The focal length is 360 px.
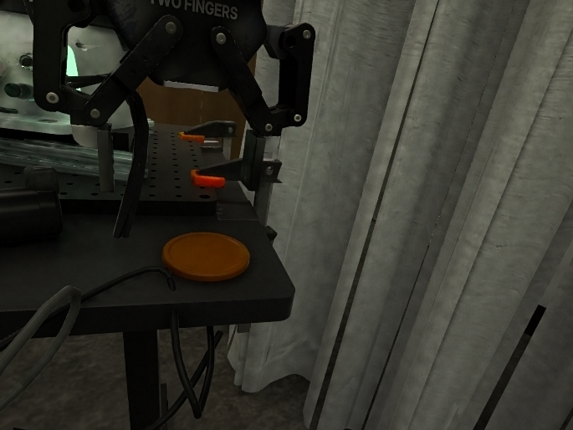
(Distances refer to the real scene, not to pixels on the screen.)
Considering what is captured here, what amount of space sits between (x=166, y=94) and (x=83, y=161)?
1563 mm

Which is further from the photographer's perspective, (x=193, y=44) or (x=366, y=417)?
(x=366, y=417)

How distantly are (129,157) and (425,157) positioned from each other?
1.922ft

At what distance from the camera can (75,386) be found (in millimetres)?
1094

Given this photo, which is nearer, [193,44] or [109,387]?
[193,44]

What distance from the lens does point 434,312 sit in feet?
2.073

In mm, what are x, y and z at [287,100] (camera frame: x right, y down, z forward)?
(0, -77, 241)

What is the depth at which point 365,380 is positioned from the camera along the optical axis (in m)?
1.001

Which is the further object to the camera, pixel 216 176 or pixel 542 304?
pixel 542 304

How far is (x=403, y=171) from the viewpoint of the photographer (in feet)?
2.428

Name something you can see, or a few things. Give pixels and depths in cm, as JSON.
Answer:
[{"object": "black cylinder", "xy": [29, 212], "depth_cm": 25.0}, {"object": "round orange lid", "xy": [219, 258], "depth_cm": 28.1}]

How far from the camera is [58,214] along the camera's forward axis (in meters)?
0.262

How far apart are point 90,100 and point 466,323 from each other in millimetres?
630

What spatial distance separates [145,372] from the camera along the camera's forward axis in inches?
22.62

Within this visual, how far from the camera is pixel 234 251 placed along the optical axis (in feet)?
0.968

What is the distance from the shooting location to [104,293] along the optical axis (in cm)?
23.0

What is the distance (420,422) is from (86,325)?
0.672 m

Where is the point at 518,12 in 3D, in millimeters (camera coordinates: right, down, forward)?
(412, -361, 643)
